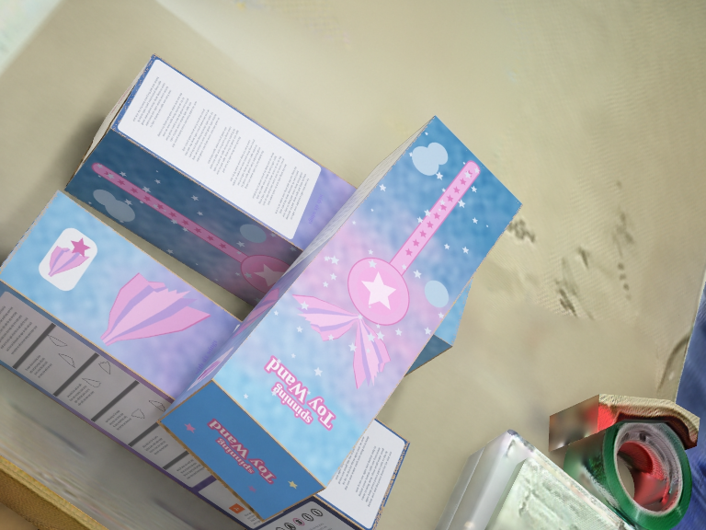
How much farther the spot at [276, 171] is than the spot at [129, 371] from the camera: 13.8 centimeters.
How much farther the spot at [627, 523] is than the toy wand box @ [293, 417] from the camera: 30.0 centimeters.
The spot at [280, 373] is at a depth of 80.9 centimeters.
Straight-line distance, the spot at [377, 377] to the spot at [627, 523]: 36.9 centimeters.
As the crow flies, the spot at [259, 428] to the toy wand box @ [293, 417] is 2.5 centimeters.
